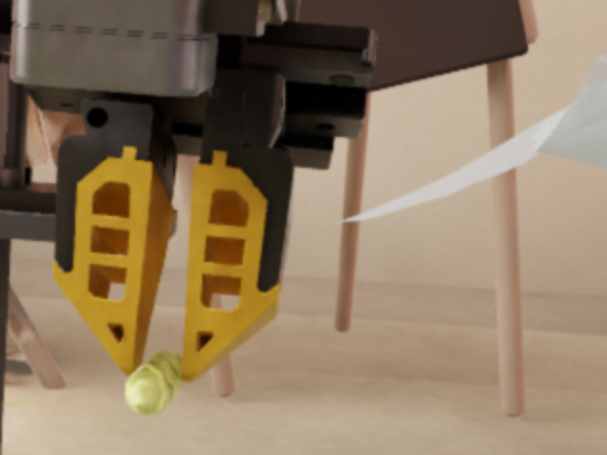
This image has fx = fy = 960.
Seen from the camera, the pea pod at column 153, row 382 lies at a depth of 24.9cm.
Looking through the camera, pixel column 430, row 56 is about 84.1cm away.
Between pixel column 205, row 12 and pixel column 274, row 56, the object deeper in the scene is pixel column 274, row 56.
